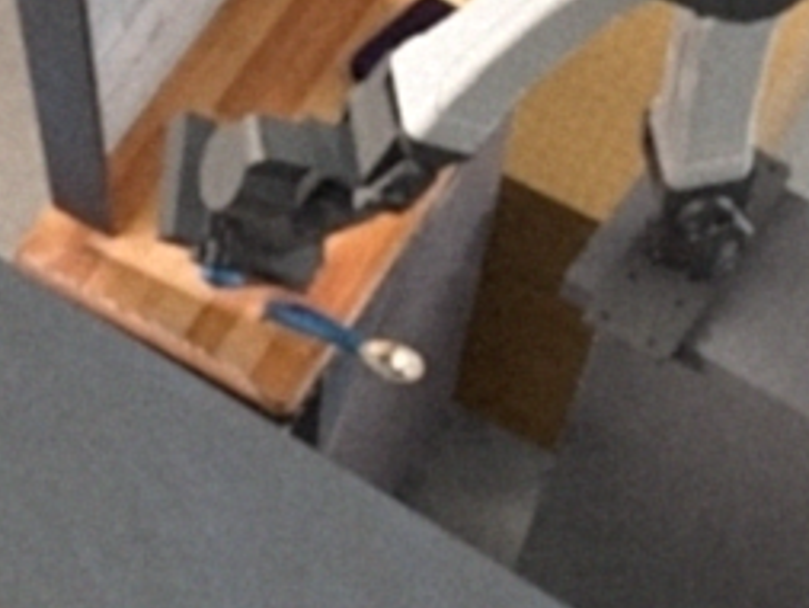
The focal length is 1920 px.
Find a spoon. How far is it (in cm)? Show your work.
Location: (334, 331)
Edge pixels: (265, 301), (419, 374)
Apparent size = √((419 − 265)² + (374 − 301)²) = 170 px
Real size ≈ 13.2 cm
Distance from the camera = focal length × real size / apparent size = 1920 × 13.2 / 170 = 149.1 cm
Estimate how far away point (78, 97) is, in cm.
137.9
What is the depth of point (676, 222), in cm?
134.2
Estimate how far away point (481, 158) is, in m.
1.70
